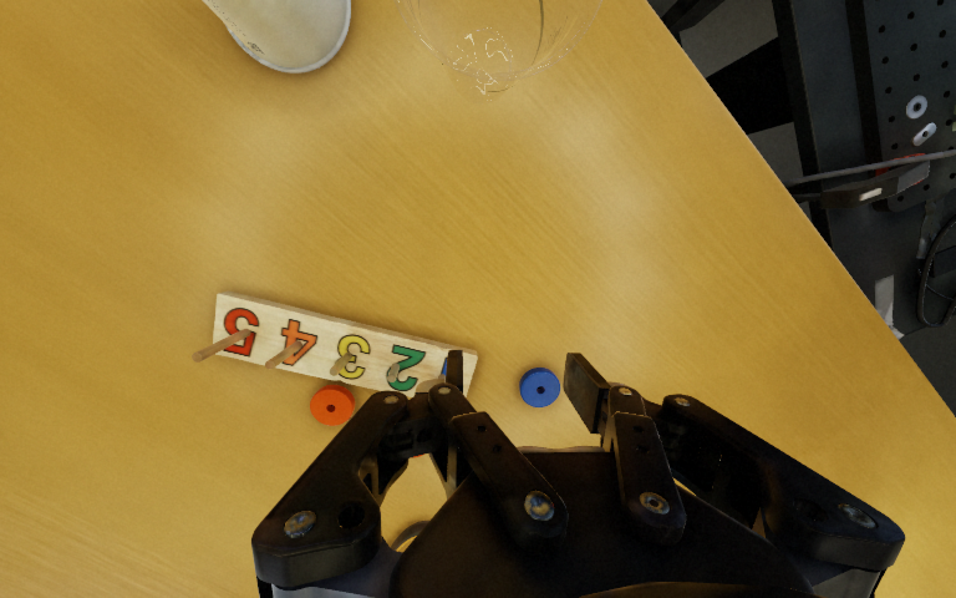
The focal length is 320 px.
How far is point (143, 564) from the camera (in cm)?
33.0
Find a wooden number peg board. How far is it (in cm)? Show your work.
Pixel: (324, 336)
Edges: (214, 326), (474, 369)
Apparent span = √((474 − 214)² + (369 − 326)²) = 264 px
Physical span ≈ 21.5 cm
Depth = focal length × physical span ÷ apparent span = 320 × 21.5 ÷ 264 = 26.1 cm
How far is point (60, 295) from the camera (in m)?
0.26
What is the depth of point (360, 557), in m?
0.06
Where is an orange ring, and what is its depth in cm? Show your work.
Pixel: (321, 410)
Edges: (310, 405), (354, 405)
Apparent span = 354 − 310 = 44 px
Physical span ≈ 3.8 cm
Depth = focal length × physical span ÷ apparent span = 320 × 3.8 ÷ 44 = 27.6 cm
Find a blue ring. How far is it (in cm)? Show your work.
Pixel: (539, 399)
Edges: (519, 387), (559, 387)
Apparent span = 559 − 519 = 40 px
Physical span ≈ 3.7 cm
Depth = focal length × physical span ÷ apparent span = 320 × 3.7 ÷ 40 = 29.6 cm
